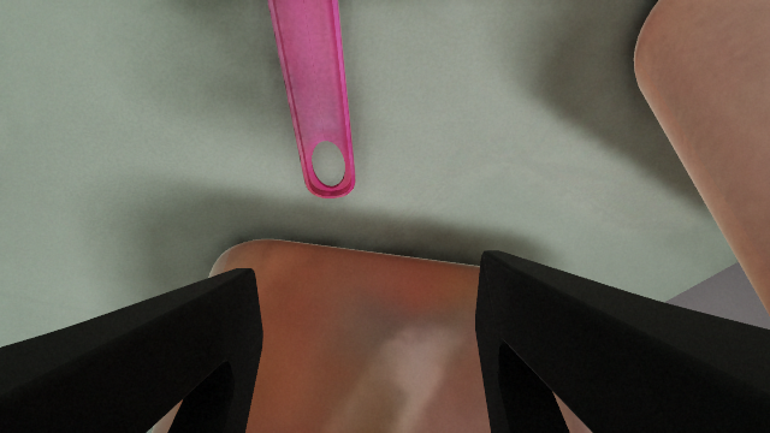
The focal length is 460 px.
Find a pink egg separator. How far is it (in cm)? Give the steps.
Location: (304, 87)
Edge pixels: (287, 100), (347, 94)
Span in the image = √((347 − 287)² + (100 − 94)²) = 60 px
Actual span ≈ 2.3 cm
Depth = focal length × actual span ÷ span in the image = 460 × 2.3 ÷ 60 = 17.6 cm
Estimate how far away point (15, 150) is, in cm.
19.4
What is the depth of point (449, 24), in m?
0.168
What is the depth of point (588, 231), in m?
0.256
